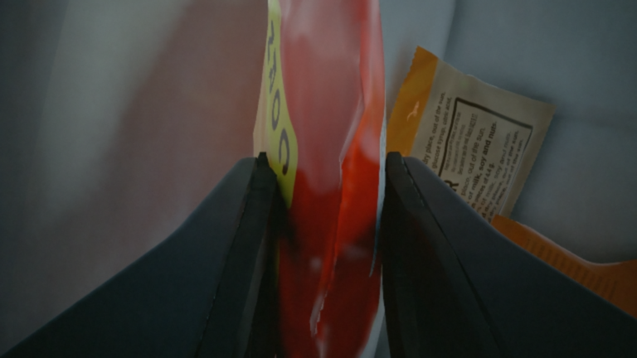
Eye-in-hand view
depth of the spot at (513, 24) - 30.1 cm
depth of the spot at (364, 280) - 9.4 cm
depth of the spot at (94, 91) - 12.0 cm
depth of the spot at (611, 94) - 28.7 cm
